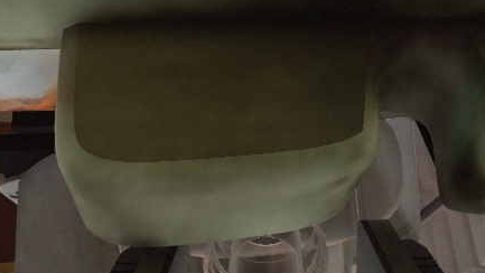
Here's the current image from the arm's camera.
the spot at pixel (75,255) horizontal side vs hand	Left.
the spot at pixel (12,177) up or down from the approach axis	Down.
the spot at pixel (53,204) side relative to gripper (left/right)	Left.
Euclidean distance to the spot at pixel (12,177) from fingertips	36.4cm.
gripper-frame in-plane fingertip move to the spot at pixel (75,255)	12.0cm to the left, 10.1cm down.
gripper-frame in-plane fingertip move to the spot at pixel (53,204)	14.0cm to the left, 7.6cm down.
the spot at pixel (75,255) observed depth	41.0cm.
